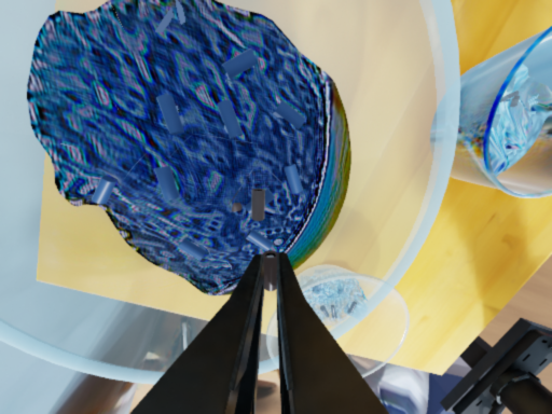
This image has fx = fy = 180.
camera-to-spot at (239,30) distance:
11.4 centimeters.
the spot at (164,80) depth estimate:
10.8 centimeters.
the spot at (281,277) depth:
7.2 centimeters.
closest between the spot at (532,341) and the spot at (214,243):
The spot at (214,243).
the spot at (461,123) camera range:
14.3 centimeters.
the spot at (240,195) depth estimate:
11.7 centimeters.
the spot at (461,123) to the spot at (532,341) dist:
37.2 centimeters.
